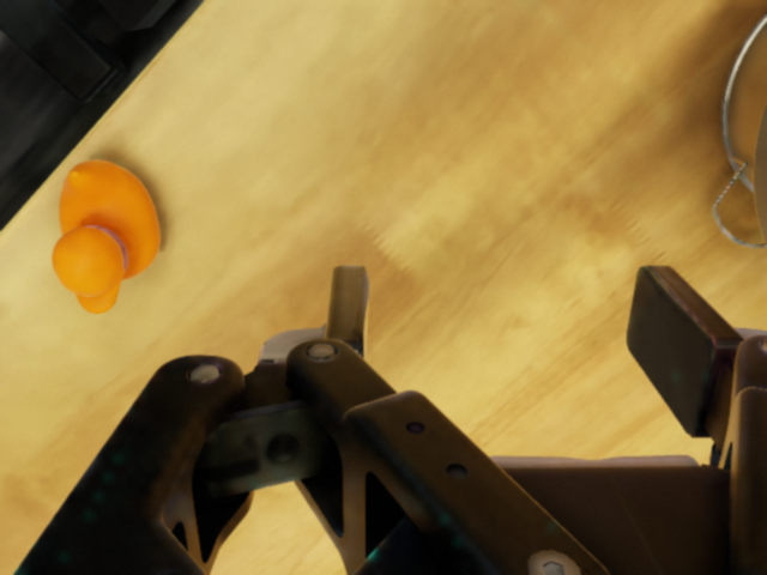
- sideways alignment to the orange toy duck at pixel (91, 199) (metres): 0.131 to the left
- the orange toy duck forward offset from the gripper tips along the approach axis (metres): 0.099
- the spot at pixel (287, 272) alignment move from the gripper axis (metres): 0.064 to the left; 0.048 down
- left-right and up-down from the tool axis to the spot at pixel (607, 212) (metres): 0.069 to the right; 0.024 down
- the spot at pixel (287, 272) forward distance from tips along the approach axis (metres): 0.123
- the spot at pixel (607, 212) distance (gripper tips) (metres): 0.144
